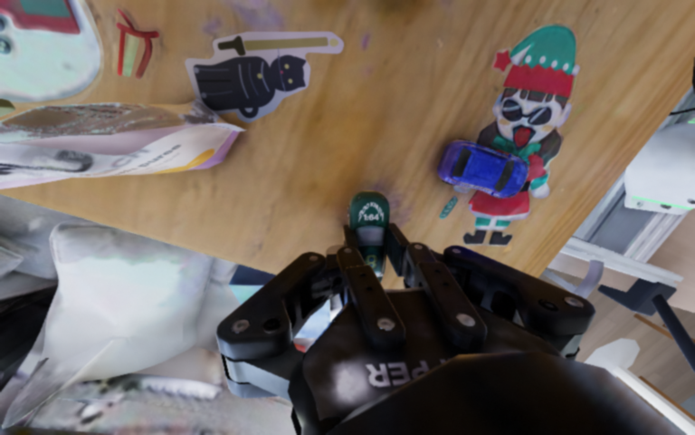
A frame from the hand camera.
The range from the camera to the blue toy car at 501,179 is one hundred seventy-one millimetres.
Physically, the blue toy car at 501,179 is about sixty-eight millimetres in length.
